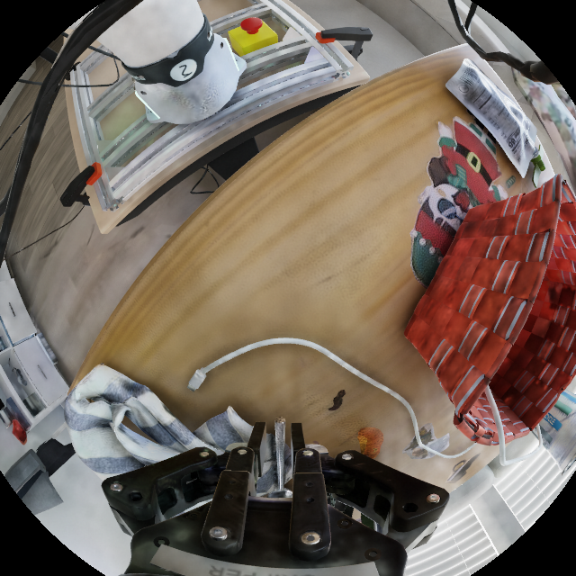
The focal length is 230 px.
depth of the food pouch @ (x=475, y=103): 4.1 inches
the metal spoon @ (x=278, y=426) distance from the white cable @ (x=199, y=375): 2.6 inches
true distance point (x=313, y=399) to the food pouch @ (x=475, y=103): 10.8 inches
more distant of point (x=265, y=28) / the metal spoon @ (x=278, y=426): point (x=265, y=28)
Euclidean distance point (x=265, y=28) to point (x=211, y=67): 7.4 inches
